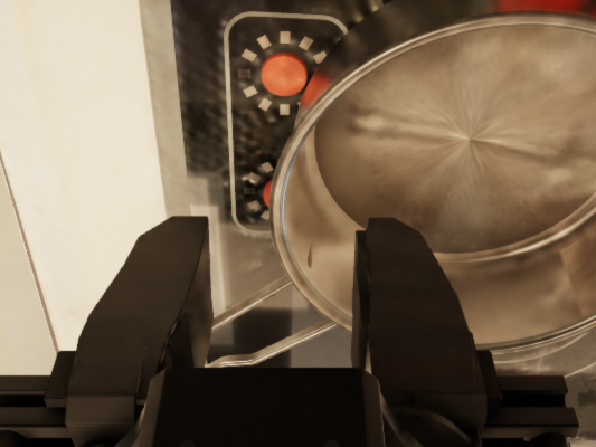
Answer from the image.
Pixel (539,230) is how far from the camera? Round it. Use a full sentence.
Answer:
Seen from the camera, pixel (539,230) lies at a depth of 21 cm.
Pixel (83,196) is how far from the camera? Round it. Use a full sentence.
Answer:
Seen from the camera, pixel (83,196) lies at a depth of 22 cm.
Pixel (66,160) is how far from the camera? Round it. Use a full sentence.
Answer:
Seen from the camera, pixel (66,160) lies at a depth of 21 cm.
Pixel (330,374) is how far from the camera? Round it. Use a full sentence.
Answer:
Seen from the camera, pixel (330,374) lies at a depth of 9 cm.
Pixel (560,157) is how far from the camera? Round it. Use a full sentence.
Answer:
Seen from the camera, pixel (560,157) lies at a depth of 19 cm.
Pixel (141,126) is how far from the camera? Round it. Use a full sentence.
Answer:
Seen from the camera, pixel (141,126) lies at a depth of 20 cm.
